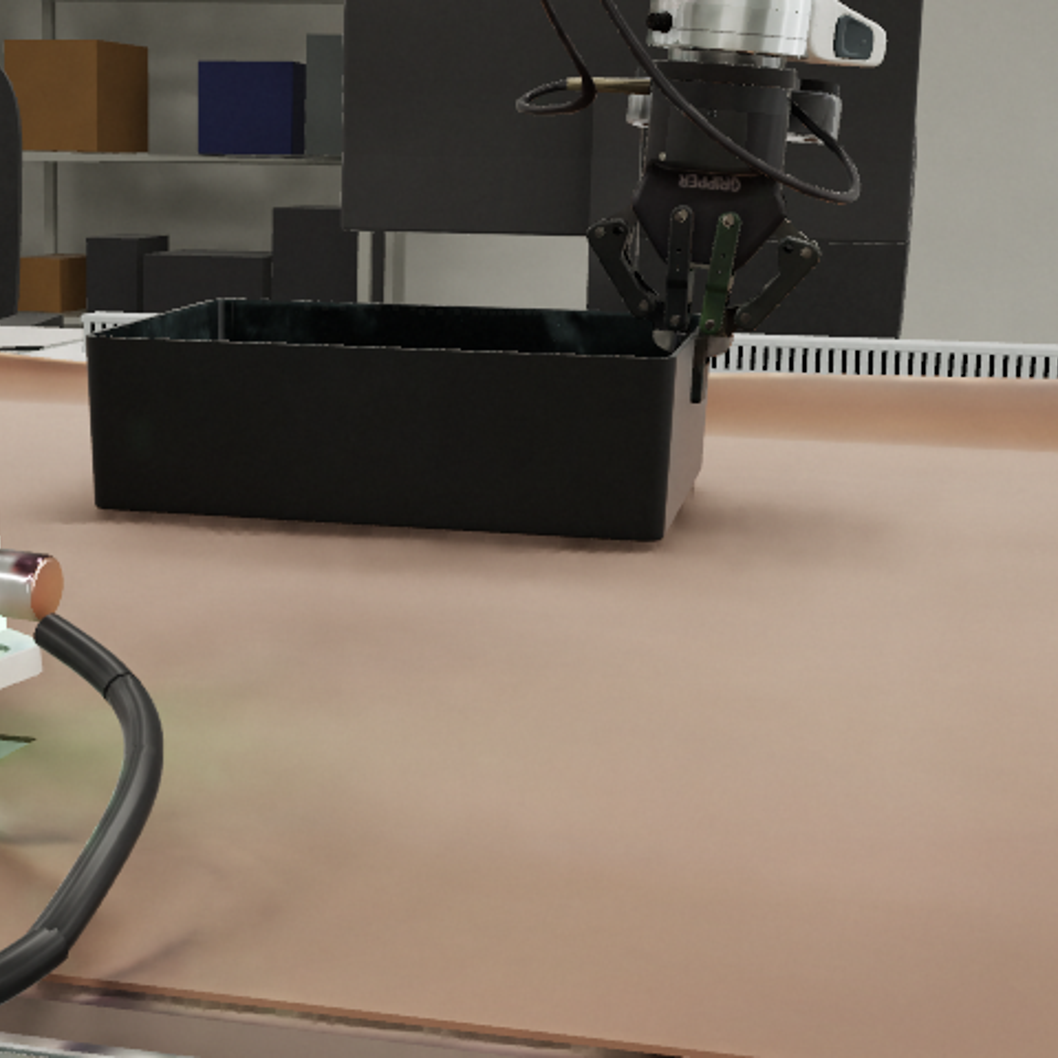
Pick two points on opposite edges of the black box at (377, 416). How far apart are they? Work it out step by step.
Actual span: about 33.9 cm
Edge pixels: (88, 406), (704, 429)
Span in pixels = sqrt((704 - 88)^2 + (429 - 406)^2) = 616 px
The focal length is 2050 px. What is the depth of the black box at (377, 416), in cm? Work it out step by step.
Distance from the camera = focal length * actual span / span in pixels = 2050 * 33.9 / 616 = 112.8 cm
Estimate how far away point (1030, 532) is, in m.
1.121
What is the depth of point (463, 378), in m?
1.061
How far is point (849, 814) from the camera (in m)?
0.626
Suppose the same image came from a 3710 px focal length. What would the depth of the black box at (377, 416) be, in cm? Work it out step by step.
Distance from the camera = focal length * actual span / span in pixels = 3710 * 33.9 / 616 = 204.2 cm
